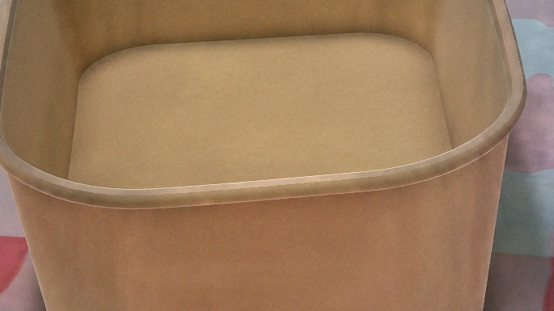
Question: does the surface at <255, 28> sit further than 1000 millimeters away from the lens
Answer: no

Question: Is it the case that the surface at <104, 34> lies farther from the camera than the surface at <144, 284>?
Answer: yes

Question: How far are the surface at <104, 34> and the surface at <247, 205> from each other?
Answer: approximately 156 millimeters

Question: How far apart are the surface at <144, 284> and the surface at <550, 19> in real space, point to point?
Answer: approximately 198 millimeters

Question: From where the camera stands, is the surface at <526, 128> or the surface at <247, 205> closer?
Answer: the surface at <247, 205>

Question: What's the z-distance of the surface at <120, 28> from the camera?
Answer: approximately 569 millimeters

